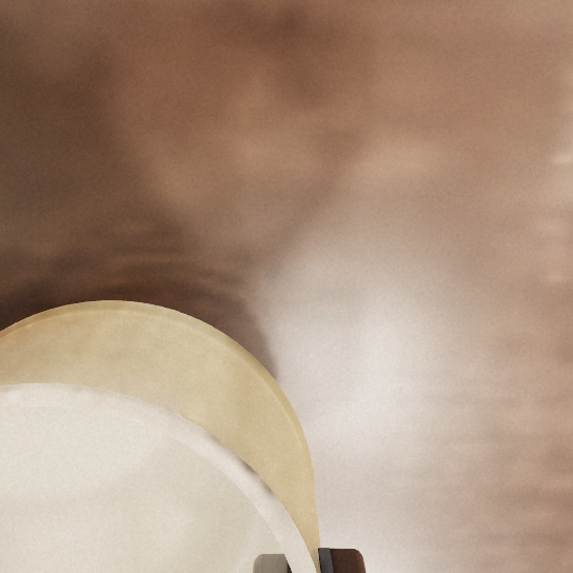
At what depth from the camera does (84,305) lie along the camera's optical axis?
195mm

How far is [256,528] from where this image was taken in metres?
0.20

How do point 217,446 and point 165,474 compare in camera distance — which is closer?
point 217,446

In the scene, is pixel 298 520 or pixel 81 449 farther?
pixel 81 449

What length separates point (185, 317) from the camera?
0.20 meters

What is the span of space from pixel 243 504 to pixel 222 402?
6.8 cm

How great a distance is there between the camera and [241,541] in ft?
0.67

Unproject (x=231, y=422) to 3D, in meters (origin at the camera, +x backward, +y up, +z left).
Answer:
(-0.137, -0.021, 0.008)

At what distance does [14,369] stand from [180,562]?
3.53 inches

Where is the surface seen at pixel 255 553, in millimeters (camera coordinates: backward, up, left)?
(-204, -61, 7)

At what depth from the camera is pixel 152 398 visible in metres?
0.12

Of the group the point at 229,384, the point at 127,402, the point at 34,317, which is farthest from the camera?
the point at 34,317

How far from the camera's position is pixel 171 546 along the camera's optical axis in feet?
0.67

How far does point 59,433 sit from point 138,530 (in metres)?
0.03

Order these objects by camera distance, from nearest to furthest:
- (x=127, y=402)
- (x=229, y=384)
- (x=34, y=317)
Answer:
(x=127, y=402) → (x=229, y=384) → (x=34, y=317)

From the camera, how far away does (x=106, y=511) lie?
0.20 metres

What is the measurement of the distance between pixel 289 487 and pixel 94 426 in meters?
0.08

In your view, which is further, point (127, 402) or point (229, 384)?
point (229, 384)

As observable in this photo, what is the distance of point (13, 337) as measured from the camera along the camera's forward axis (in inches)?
6.56

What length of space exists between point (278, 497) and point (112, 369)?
32 millimetres

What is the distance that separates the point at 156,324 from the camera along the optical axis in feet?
0.58

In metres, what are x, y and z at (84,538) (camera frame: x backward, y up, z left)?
(-0.203, -0.058, 0.046)
